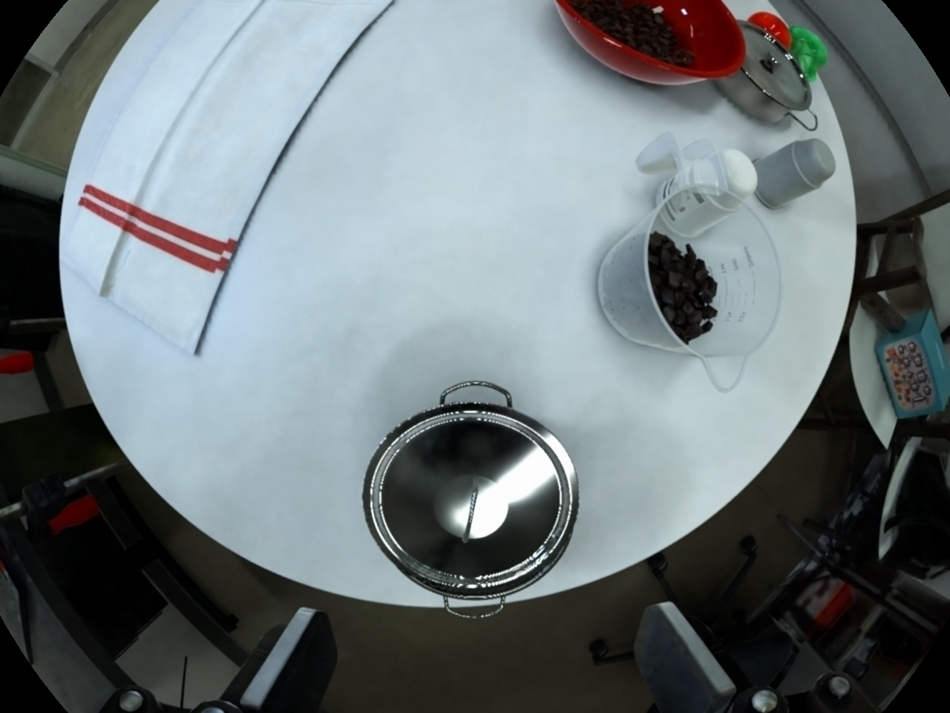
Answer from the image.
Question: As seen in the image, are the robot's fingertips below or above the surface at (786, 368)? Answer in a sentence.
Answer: The robot's fingertips appear below the surface at (786, 368) in the image.

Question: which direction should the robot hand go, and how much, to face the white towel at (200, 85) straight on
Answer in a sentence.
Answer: Before approaching the white towel, the arm must first move 25.1cm to the left and 31.2cm up.

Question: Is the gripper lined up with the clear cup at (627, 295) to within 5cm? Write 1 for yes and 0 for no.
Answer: 0

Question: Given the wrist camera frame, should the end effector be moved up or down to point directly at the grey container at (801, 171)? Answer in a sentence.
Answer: In the wrist camera image, pointing straight at the grey container at (801, 171) requires the gripper to move up.

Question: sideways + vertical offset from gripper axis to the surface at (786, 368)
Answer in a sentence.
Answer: Relative to where the gripper currently aims, the surface at (786, 368) lies 24.6cm to the right and 5.7cm up.

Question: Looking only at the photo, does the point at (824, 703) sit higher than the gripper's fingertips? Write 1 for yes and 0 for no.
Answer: 0.

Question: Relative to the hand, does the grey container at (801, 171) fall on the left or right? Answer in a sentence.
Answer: In this image, the grey container at (801, 171) sits on the gripper's right.

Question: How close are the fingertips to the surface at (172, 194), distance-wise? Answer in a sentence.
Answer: Measured at the fingertips, my distance to the surface at (172, 194) is 35.0cm.

